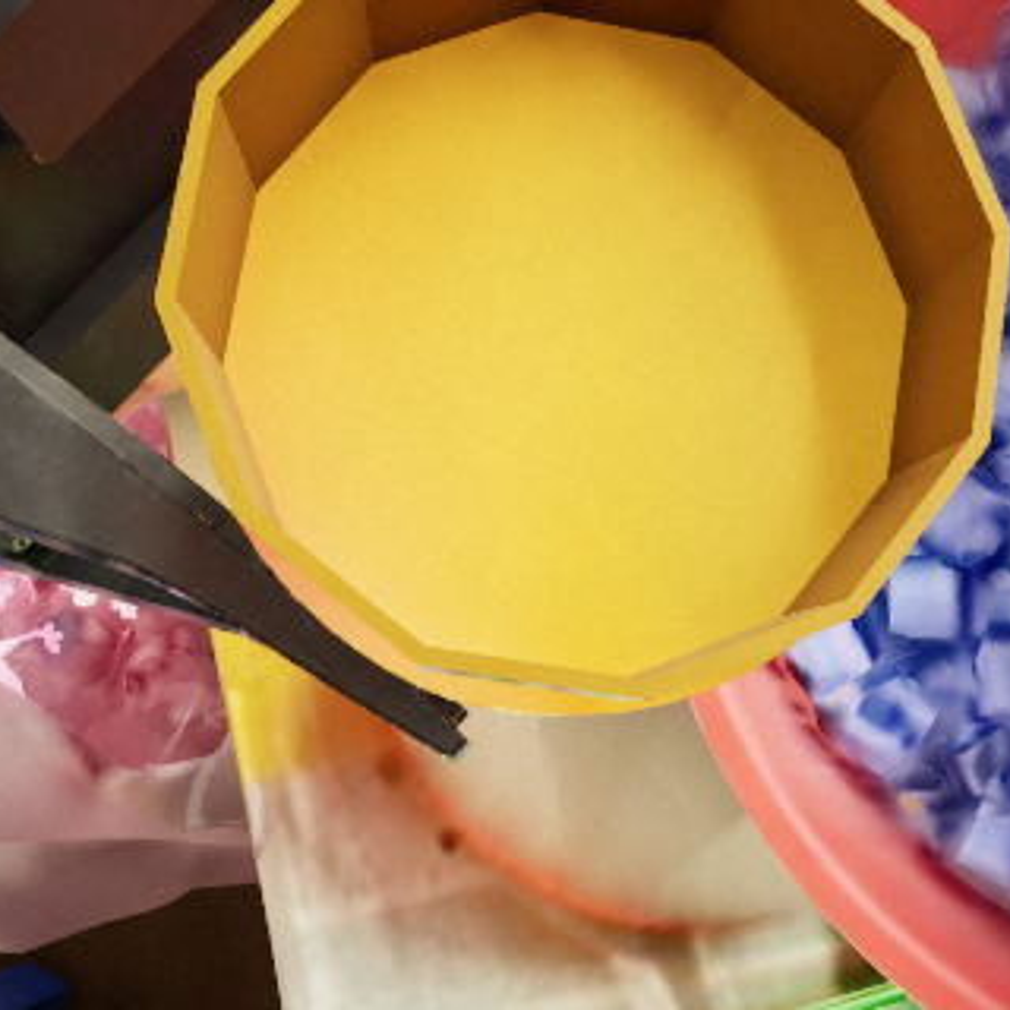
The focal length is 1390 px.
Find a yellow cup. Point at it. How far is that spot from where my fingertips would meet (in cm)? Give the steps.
Where the fingertips would meet: at (656, 643), depth ≈ 8.3 cm
Yellow cup: at (433, 247), depth ≈ 12.3 cm
Forward = object depth - fingertip depth = 12.3 - 8.3 = 4.0 cm
Right of the fingertips ≈ -1.8 cm
Down from the fingertips ≈ -3.1 cm
Total distance = sqrt(forward^2 + right^2 + down^2) = sqrt(4.0^2 + (-1.8)^2 + (-3.1)^2) = 5.4 cm
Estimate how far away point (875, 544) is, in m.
0.106
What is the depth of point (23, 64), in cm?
14.3
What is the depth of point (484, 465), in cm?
12.1
